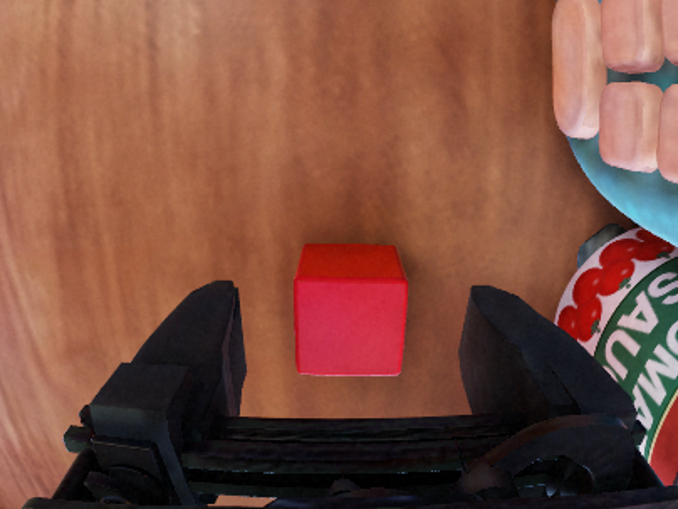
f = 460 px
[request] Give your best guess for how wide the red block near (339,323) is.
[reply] 0.029 m
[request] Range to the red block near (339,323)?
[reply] 0.119 m
